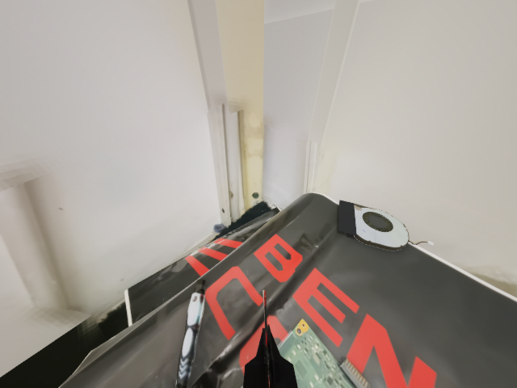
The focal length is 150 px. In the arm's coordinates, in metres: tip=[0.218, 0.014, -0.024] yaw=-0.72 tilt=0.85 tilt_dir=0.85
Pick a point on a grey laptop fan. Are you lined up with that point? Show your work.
Grey laptop fan: at (380, 225)
Where the gripper would land, going straight down: (264, 336)
Offset right in the picture ≈ 0.196 m
Offset up in the picture ≈ 0.135 m
Picture right, in the arm's axes = (cos(yaw), sin(yaw)) = (cos(-0.72), sin(-0.72)) = (0.752, -0.659)
Picture up, in the arm's axes = (-sin(yaw), cos(yaw)) = (0.659, 0.752)
Move = offset right × picture right + offset up × picture up = 0.196 × (0.752, -0.659) + 0.135 × (0.659, 0.752) = (0.236, -0.028) m
New position = tip + move = (0.218, 0.014) + (0.236, -0.028) = (0.454, -0.014) m
Length of the move = √(0.236² + (-0.028)²) = 0.238 m
Lined up (within 0.02 m)? 0.238 ≥ 0.02, so no
